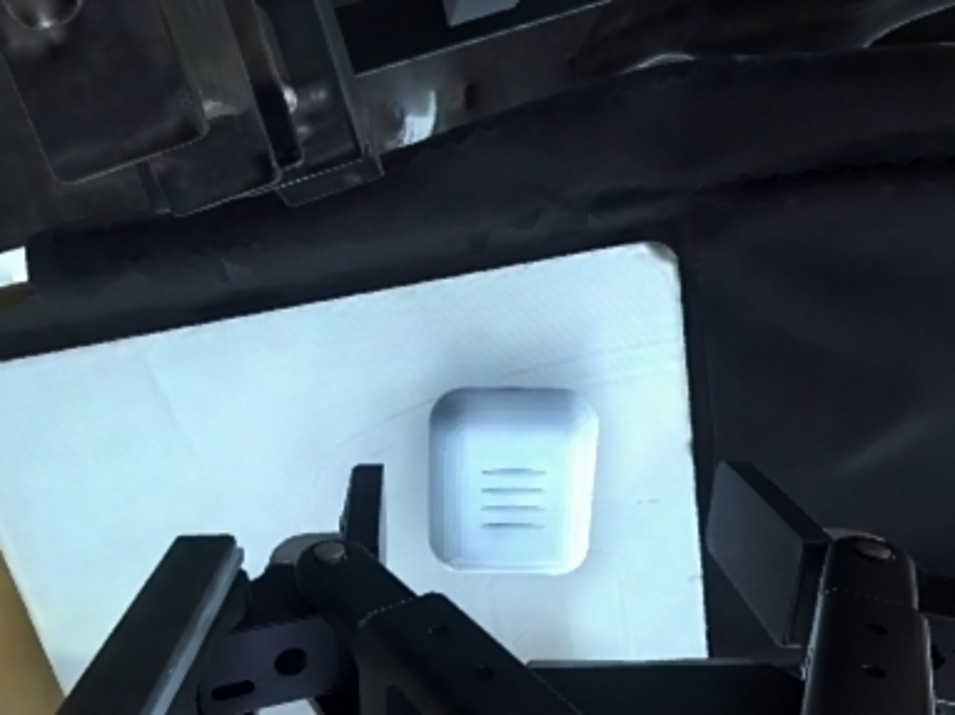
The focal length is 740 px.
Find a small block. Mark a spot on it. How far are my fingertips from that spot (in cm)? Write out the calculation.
Where the fingertips would meet: at (547, 487), depth ~ 16.9 cm
Small block: at (492, 501), depth ~ 18.7 cm
Forward = object depth - fingertip depth = 18.7 - 16.9 = 1.8 cm
Right of the fingertips ~ -1.0 cm
Down from the fingertips ~ 0.6 cm
Total distance = sqrt(forward**2 + right**2 + down**2) = sqrt(1.8**2 + (-1.0)**2 + 0.6**2) = 2.1 cm
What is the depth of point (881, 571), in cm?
11.1
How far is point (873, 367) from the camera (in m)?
0.19
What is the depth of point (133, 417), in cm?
20.4
